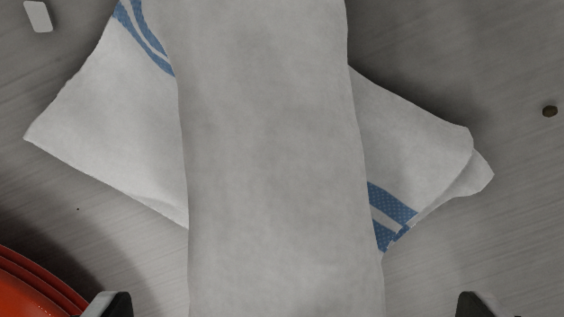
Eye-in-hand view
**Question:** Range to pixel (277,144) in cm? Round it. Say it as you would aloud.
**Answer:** ten centimetres

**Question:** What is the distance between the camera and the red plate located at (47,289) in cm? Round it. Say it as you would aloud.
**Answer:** seventeen centimetres

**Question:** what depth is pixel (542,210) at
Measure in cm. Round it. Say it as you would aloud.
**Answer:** nineteen centimetres

